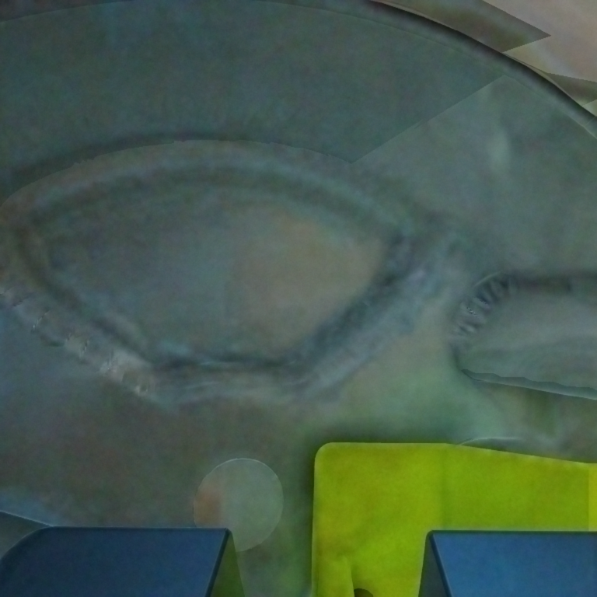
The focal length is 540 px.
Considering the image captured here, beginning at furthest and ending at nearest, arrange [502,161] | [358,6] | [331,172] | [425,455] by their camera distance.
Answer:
[331,172]
[425,455]
[502,161]
[358,6]

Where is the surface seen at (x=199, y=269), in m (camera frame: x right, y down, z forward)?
(-0.030, -0.009, 0.165)

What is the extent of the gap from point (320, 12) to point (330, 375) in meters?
0.10

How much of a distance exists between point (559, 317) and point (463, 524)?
0.06 m

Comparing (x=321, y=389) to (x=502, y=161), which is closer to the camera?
(x=502, y=161)

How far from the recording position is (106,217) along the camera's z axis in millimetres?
156

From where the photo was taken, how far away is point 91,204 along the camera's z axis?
0.507 ft

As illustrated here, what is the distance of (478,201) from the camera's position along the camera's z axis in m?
0.15

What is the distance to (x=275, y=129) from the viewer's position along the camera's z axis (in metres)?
0.15

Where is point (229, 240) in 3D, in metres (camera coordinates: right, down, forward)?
(-0.021, -0.018, 0.167)

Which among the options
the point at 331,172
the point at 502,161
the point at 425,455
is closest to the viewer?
the point at 502,161

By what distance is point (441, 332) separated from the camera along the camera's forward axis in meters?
0.17

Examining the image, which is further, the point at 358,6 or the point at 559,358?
the point at 559,358

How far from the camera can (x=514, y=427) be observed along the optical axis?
17.9cm

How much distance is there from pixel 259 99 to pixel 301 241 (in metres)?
0.06

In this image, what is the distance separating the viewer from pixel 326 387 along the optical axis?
162 mm

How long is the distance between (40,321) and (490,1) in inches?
4.96

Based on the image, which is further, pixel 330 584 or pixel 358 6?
pixel 330 584

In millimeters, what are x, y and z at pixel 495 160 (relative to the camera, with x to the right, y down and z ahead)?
(46, -32, 124)

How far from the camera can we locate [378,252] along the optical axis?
0.18m

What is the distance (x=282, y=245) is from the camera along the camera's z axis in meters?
0.17

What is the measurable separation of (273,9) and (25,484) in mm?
128

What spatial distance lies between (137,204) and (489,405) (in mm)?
128
